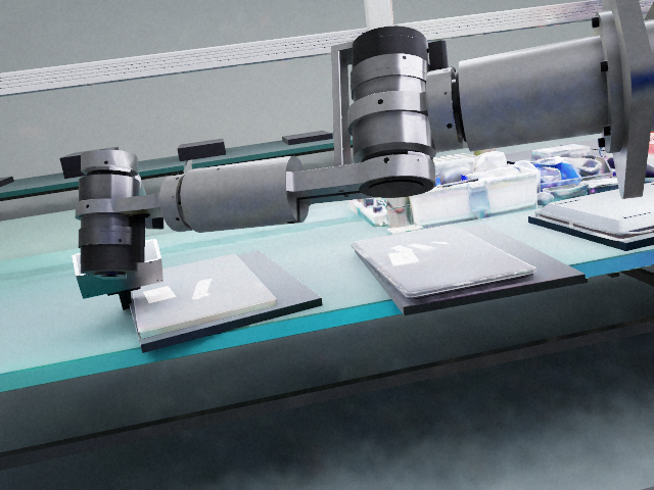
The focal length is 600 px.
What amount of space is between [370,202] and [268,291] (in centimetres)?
63.8

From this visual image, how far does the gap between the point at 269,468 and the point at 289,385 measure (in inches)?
20.77

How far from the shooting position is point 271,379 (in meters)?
2.454

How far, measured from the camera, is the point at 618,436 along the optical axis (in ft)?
5.897

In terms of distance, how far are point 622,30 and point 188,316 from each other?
0.775m

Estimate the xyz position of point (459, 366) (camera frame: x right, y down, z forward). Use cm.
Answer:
(43.7, 40.3, 198.9)

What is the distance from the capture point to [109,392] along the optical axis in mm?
2531

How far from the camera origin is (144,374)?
2.662 m

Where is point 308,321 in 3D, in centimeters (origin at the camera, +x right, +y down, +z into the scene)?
(-3.2, 12.9, 102.2)

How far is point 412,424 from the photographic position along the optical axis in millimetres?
2005

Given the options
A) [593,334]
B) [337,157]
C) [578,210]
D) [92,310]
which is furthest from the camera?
[593,334]

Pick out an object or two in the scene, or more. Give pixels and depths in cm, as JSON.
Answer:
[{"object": "grey panel", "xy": [200, 280], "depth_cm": 120.6}, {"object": "white bin", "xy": [446, 205], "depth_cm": 147.3}]

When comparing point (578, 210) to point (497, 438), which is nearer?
point (578, 210)

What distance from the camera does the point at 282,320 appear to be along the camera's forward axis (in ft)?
3.332

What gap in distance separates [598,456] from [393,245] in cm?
100.1

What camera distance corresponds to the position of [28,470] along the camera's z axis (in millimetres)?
2042

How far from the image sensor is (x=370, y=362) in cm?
247.8

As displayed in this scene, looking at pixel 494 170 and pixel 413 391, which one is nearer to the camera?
pixel 494 170
